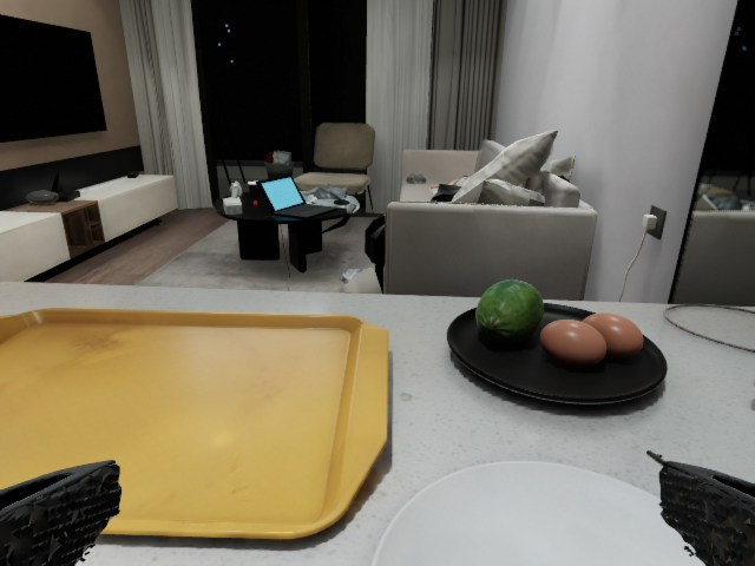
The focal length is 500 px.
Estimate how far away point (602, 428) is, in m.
0.396
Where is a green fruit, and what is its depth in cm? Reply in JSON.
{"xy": [516, 316], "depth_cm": 47.7}
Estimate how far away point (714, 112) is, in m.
1.249
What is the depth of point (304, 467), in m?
0.347
